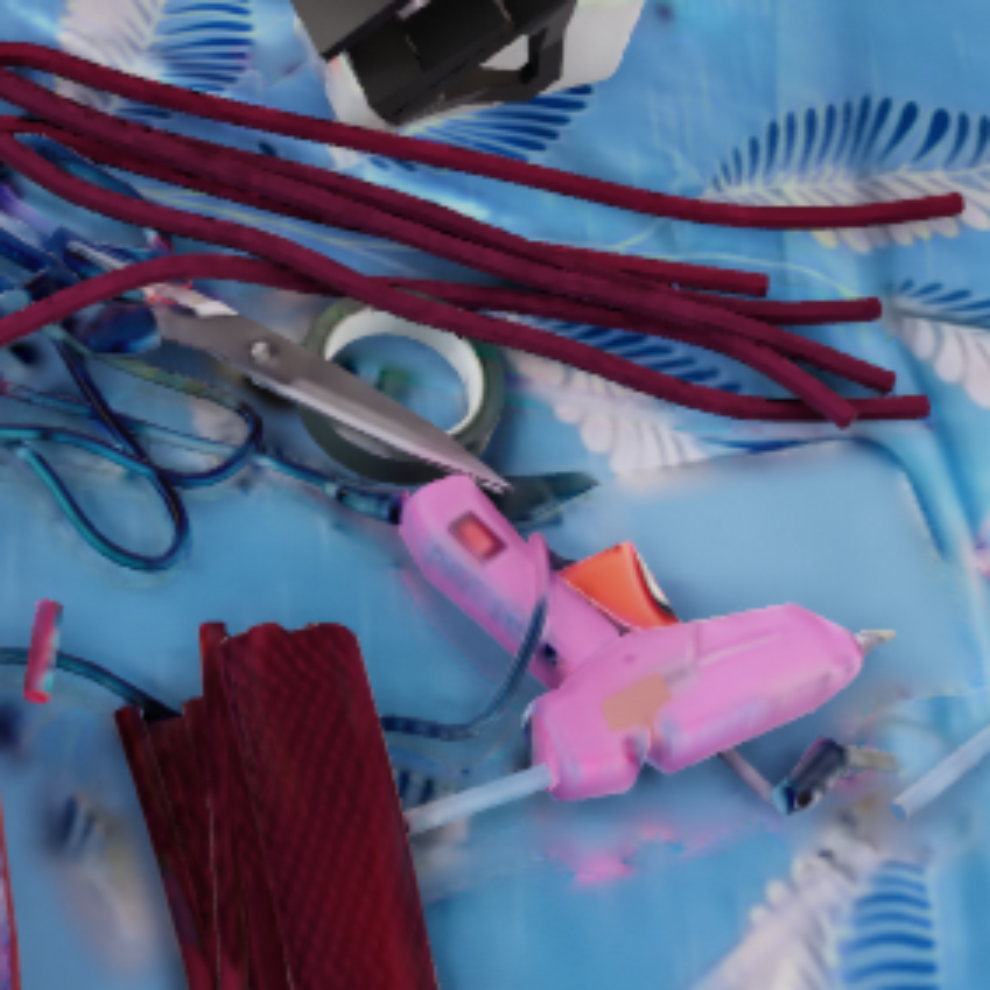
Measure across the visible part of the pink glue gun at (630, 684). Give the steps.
Real size ~ 6.6 cm
Endpoints: (578, 563), (668, 772)
Size in the image = sqrt((668 - 578)**2 + (772 - 563)**2) = 228 px
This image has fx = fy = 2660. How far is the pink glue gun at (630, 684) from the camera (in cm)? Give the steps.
Distance from the camera = focal length * real size / size in the image = 2660 * 6.6 / 228 = 77.0 cm
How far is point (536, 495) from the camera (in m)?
0.781
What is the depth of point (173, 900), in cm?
69.5
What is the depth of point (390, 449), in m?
0.765
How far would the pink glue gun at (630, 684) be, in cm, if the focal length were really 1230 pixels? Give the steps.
Distance from the camera = focal length * real size / size in the image = 1230 * 6.6 / 228 = 35.6 cm
